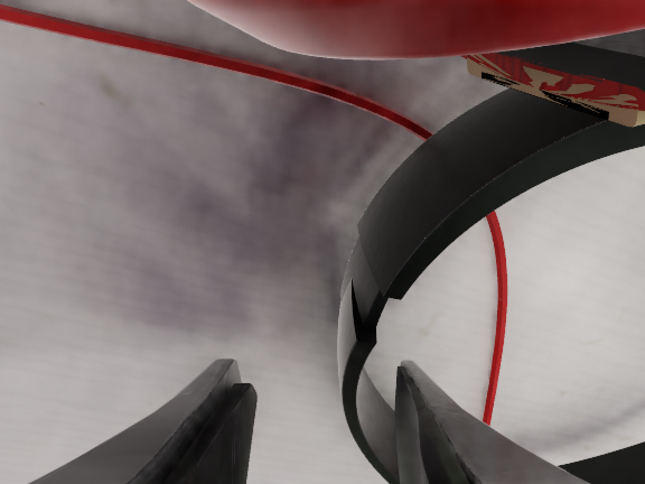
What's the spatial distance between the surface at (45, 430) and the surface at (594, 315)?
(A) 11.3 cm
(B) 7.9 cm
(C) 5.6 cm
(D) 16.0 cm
D
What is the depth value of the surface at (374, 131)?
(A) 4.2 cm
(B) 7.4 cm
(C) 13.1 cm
C
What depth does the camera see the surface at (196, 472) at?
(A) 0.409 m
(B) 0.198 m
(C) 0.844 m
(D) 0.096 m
D
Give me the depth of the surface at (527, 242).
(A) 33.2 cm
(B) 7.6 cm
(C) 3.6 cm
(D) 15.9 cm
D
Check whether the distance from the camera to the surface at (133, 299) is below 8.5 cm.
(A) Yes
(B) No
B
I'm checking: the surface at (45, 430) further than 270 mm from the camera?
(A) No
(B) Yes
A
